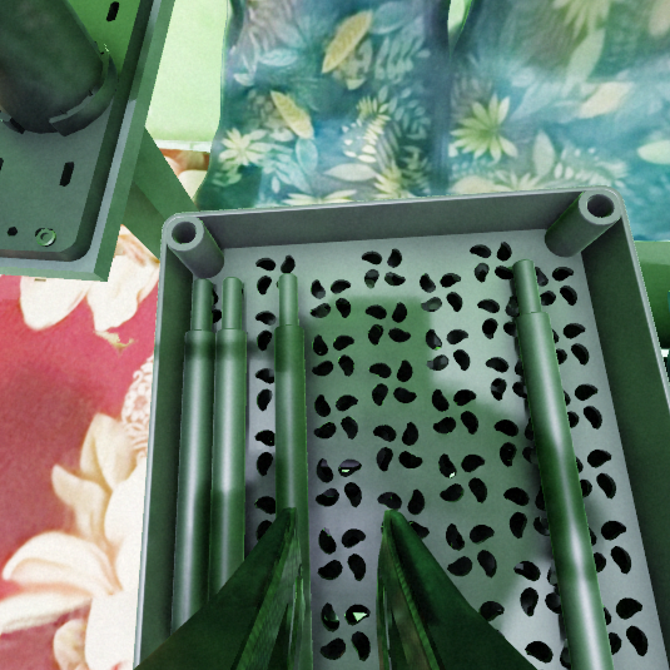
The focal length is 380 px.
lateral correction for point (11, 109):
Left.
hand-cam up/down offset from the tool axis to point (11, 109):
12 centimetres up.
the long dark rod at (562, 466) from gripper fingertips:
9 centimetres.
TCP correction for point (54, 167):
15 centimetres left, 9 centimetres up.
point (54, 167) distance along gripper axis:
15 centimetres.
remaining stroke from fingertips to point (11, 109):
15 centimetres.
